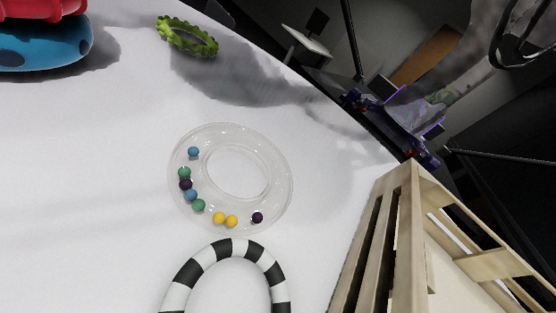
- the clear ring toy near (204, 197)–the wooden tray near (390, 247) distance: 4.9 inches.
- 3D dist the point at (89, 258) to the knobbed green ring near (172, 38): 8.2 inches.
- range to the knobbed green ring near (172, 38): 7.5 inches.
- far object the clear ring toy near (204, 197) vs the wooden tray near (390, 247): The wooden tray.
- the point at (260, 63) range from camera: 11.8 inches.
